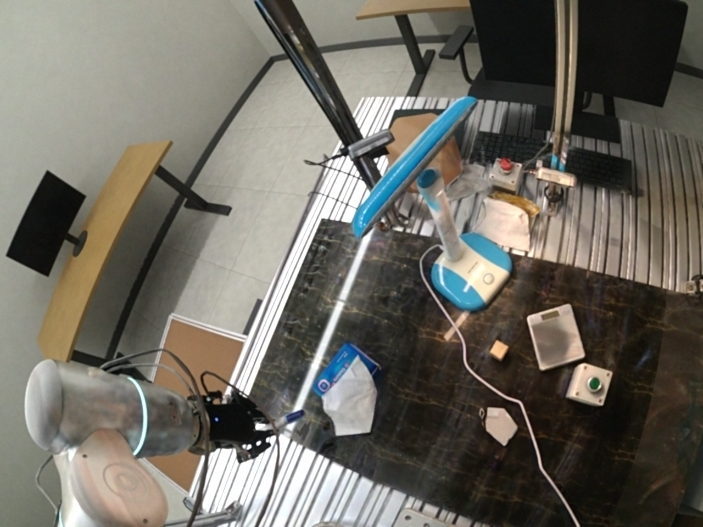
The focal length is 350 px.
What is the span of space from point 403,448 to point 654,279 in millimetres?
703

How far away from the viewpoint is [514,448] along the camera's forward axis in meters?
0.60

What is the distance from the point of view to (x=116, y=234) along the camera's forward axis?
1631mm

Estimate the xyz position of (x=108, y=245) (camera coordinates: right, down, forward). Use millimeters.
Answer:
(-1368, -104, 1629)

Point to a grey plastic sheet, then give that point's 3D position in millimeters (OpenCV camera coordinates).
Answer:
[469, 185], at (309, -205, 859)

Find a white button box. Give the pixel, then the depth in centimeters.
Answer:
(584, 381), 53.3 centimeters

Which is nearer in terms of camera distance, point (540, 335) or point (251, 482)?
point (540, 335)

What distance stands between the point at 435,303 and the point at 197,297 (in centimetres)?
187.2

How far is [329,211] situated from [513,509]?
3.022ft

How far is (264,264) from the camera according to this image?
206.2 centimetres

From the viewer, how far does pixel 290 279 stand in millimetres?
1004

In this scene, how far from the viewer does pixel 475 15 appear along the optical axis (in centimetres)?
67.6

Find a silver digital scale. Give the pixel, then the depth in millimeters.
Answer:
(558, 326), 644 millimeters

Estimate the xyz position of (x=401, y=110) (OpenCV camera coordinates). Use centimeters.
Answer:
(16.8, -51.7, 109.1)

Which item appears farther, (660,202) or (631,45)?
(660,202)

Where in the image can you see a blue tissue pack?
(345, 392)

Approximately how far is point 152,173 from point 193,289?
0.86 m

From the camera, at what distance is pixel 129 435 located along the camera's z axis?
11.15 inches

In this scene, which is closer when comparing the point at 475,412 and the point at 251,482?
the point at 475,412

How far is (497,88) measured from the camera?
4.322 ft

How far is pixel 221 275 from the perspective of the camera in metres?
2.18
